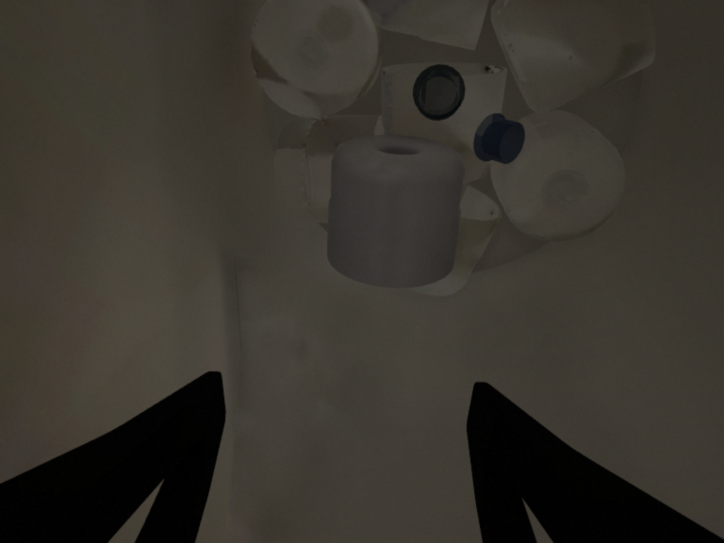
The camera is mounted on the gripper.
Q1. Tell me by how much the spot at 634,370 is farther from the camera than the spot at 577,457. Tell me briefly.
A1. Depth difference is 11.0 cm.

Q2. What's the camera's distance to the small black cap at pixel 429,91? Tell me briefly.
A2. I'd say 21.2 cm.

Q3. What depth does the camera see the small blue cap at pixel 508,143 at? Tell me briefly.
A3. Maybe 23.2 cm.

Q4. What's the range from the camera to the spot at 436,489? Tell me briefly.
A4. The depth is 17.5 cm.

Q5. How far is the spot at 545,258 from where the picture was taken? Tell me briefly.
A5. 28.6 cm or so.

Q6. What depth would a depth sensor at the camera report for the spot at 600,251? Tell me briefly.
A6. Roughly 24.9 cm.

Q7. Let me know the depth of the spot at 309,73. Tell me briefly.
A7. That's 22.8 cm.

